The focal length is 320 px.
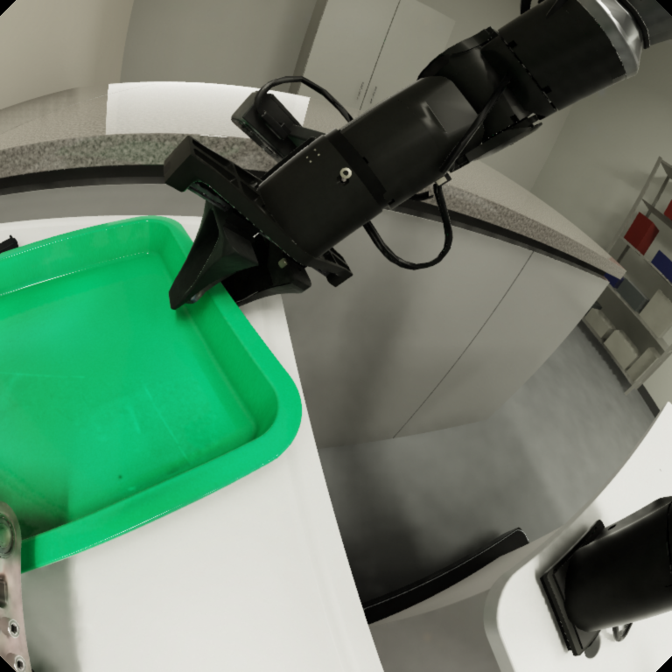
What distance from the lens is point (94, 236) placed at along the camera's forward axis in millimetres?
212

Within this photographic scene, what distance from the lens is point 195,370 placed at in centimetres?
18.9

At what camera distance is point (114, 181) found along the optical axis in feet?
0.97

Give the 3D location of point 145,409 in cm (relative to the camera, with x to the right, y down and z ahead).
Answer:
(-11.0, 4.2, 15.9)

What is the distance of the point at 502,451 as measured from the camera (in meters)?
1.17

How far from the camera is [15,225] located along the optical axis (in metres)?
0.23

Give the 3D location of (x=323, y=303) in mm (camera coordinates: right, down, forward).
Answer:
(-21, -54, 527)

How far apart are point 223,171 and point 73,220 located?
289mm

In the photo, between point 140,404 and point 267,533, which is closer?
point 267,533

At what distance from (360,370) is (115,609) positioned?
639 mm

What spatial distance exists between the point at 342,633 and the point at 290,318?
466 millimetres

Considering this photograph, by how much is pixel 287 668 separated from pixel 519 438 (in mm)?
1469

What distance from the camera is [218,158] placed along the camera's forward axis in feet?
0.44

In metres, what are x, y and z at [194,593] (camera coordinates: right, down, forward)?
(-0.065, 0.118, 0.103)

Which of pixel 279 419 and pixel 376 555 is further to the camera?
pixel 376 555

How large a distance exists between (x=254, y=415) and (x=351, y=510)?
2.730ft

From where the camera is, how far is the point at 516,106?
0.12m

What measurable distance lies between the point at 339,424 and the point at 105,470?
0.78m

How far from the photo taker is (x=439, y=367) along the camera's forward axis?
791 millimetres

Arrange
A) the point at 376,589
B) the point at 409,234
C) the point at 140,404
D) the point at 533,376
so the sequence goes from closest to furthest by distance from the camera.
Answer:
the point at 140,404
the point at 409,234
the point at 376,589
the point at 533,376

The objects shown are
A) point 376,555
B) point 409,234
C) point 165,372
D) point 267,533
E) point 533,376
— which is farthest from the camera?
point 533,376

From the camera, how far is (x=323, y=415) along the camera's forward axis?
0.81 meters
